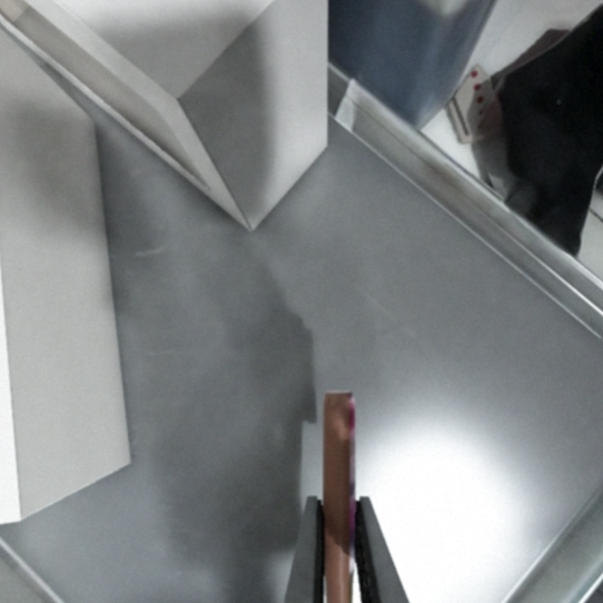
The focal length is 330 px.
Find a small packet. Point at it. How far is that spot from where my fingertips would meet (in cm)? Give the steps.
Where the fingertips would meet: at (338, 524), depth: about 14.1 cm
Small packet: at (465, 105), depth: about 24.7 cm
Ahead = object depth - fingertip depth = 24.7 - 14.1 = 10.6 cm
Right of the fingertips: about 10.0 cm
Down from the fingertips: about -25.3 cm
Straight-line distance = sqrt(ahead^2 + right^2 + down^2) = sqrt(10.6^2 + 10.0^2 + (-25.3)^2) = 29.2 cm
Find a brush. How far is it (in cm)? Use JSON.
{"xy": [338, 514], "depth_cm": 13.0}
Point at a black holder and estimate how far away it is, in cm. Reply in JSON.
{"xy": [545, 107], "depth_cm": 21.4}
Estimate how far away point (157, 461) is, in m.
0.227
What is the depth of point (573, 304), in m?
0.223
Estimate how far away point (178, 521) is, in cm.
22.3
